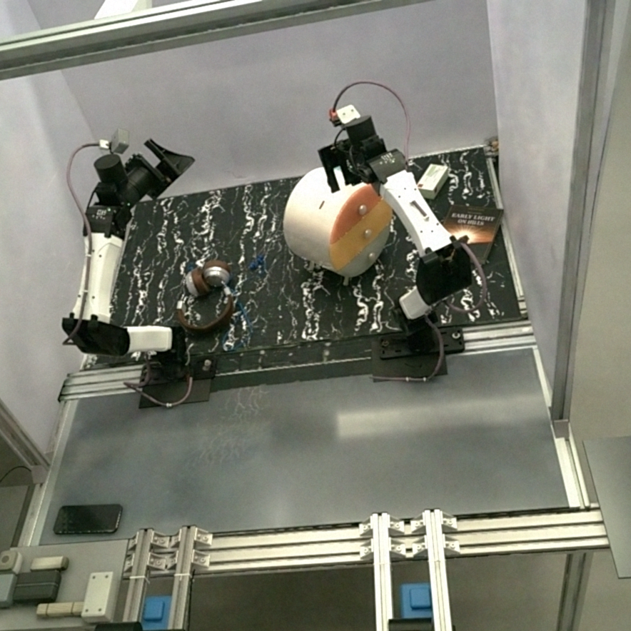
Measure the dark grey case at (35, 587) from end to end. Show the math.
Real span ≈ 9.5 cm
Endpoints: (14, 588), (59, 586)
Span in the image = √((59 − 14)² + (588 − 586)²) = 45 px
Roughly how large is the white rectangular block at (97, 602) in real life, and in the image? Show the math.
Real span ≈ 9.9 cm
Endpoints: (94, 622), (104, 571)
Span in the image = √((104 − 94)² + (622 − 571)²) = 52 px
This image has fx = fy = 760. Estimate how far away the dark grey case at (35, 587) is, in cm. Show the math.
Distance = focal length × real span ÷ span in the image = 760 × 9.5 ÷ 45 = 160.4 cm
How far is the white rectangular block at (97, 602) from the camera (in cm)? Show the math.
Distance = focal length × real span ÷ span in the image = 760 × 9.9 ÷ 52 = 144.7 cm
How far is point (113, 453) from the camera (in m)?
1.80
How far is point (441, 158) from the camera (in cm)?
226.3
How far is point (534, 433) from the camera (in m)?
1.59
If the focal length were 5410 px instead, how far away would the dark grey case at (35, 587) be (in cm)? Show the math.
Distance = focal length × real span ÷ span in the image = 5410 × 9.5 ÷ 45 = 1142.1 cm
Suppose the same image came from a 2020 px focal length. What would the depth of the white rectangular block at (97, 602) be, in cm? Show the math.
Distance = focal length × real span ÷ span in the image = 2020 × 9.9 ÷ 52 = 384.6 cm
